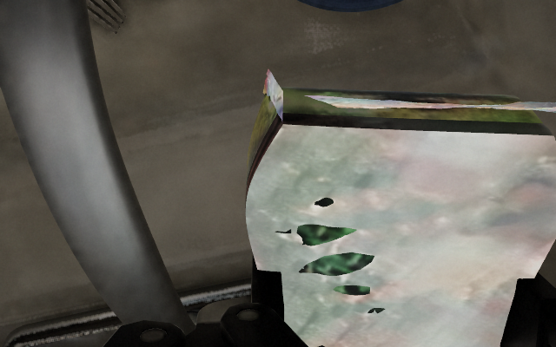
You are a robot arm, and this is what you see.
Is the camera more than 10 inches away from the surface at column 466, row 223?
no
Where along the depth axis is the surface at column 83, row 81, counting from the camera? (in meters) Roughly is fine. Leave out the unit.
0.15
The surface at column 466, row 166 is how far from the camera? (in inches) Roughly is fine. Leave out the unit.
5
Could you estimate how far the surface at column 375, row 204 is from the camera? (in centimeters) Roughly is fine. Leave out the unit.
13
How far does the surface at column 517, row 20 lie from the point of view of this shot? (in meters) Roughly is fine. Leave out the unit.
0.41
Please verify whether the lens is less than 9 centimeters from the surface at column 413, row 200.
no
